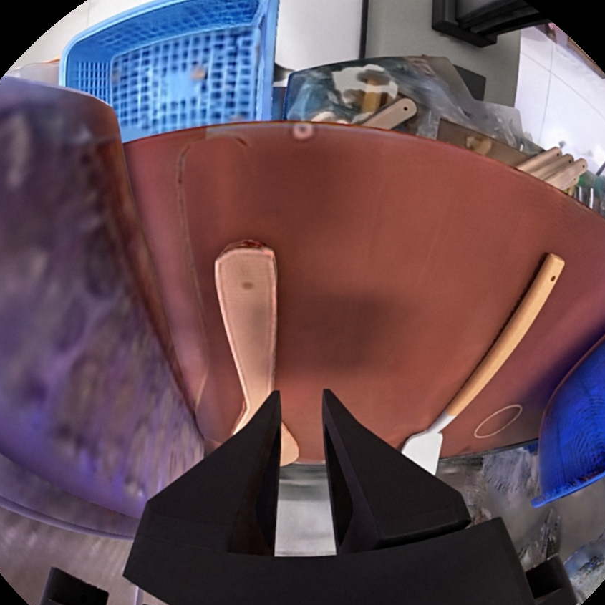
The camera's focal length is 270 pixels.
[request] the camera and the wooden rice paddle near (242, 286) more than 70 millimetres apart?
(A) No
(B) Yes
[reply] (B) Yes
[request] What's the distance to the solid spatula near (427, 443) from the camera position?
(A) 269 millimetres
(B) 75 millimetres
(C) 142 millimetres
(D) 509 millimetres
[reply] (A) 269 millimetres
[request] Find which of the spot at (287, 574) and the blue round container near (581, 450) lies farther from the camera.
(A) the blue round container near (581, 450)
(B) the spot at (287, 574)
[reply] (A) the blue round container near (581, 450)
